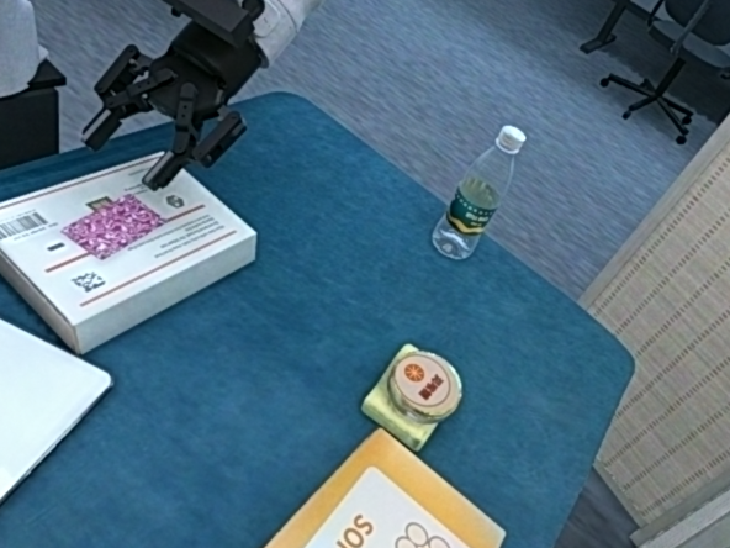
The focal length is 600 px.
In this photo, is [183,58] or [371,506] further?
[183,58]

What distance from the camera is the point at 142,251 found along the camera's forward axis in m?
0.635

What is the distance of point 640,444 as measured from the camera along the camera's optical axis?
137.3cm

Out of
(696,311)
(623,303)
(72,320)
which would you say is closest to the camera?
(72,320)

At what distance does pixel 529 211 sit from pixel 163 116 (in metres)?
1.358

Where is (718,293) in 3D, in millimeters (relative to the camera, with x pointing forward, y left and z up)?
(1136, -718, -39)

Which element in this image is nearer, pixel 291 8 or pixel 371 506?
pixel 371 506

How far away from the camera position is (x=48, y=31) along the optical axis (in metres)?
2.130

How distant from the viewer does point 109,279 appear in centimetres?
60.1

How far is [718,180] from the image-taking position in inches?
42.76

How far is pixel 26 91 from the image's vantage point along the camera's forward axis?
80.9cm

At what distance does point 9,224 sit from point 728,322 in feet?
3.923

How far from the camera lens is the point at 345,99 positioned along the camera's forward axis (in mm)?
2435

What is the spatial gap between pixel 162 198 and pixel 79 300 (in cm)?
16.0

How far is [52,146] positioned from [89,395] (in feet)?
1.545

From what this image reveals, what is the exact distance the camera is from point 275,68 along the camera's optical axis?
7.959 feet

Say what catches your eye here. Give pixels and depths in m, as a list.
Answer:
- yellow sponge (387, 420): 0.612 m
- clear water bottle (485, 184): 0.736 m
- pink rectangle (94, 230): 0.633 m

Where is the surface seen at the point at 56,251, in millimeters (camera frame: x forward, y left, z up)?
(606, 286, 24)
